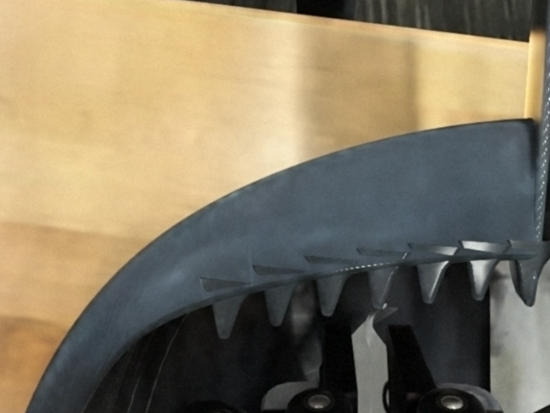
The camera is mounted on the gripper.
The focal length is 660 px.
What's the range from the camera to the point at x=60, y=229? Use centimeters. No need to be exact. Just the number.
20
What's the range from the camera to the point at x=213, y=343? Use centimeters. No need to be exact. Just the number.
18
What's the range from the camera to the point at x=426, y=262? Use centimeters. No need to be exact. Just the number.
11
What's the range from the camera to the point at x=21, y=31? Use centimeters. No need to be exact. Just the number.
22
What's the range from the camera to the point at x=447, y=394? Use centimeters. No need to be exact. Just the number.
12
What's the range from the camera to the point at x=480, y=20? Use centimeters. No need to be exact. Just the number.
131
